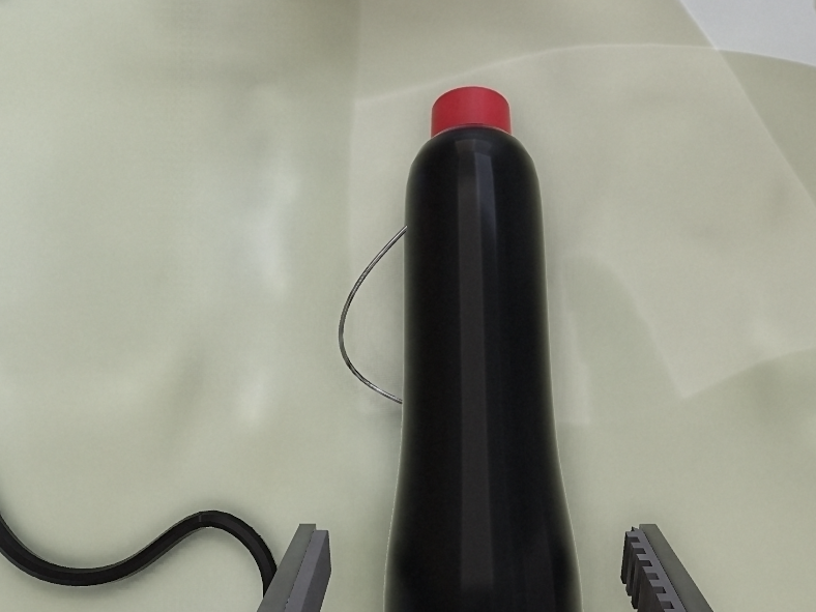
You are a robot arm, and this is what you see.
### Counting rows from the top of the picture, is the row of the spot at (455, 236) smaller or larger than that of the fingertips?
Smaller

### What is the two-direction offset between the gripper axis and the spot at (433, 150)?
Left by 10 millimeters, then up by 85 millimeters

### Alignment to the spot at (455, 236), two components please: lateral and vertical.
Left by 5 millimeters, then up by 66 millimeters

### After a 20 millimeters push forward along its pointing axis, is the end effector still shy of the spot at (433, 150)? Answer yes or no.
Yes

